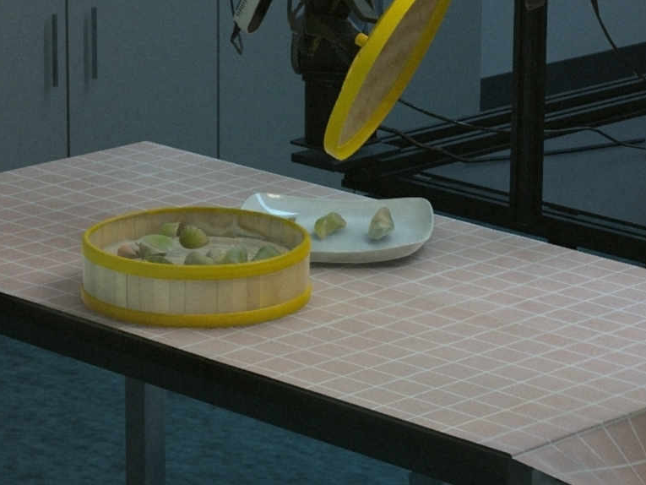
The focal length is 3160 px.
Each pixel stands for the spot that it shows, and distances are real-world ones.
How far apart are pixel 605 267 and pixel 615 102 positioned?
0.830 meters

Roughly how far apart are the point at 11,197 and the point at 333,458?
1.435m

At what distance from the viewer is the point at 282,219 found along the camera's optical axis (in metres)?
3.614

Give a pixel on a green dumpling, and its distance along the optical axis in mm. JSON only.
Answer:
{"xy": [327, 226], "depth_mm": 3771}

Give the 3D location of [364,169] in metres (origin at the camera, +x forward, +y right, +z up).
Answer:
(4.218, 0.055, 0.097)

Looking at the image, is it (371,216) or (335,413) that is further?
(371,216)

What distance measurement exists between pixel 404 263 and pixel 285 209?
9.49 inches

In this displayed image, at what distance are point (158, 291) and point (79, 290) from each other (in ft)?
0.574

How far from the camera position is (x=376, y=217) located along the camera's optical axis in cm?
378.0

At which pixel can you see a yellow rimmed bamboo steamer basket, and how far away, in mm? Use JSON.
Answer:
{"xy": [243, 281], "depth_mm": 3438}

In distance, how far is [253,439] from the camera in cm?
537.3

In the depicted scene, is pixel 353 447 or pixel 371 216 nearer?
pixel 353 447

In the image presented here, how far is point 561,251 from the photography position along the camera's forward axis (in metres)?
3.750

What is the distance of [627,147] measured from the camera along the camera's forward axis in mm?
4323

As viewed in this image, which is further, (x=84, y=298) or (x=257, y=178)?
(x=257, y=178)

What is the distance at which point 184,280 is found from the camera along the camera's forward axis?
3.424 m

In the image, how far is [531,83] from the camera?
3922mm

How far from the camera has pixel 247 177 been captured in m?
4.081

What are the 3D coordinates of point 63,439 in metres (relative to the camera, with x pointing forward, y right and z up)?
(5.366, -0.440, -0.334)
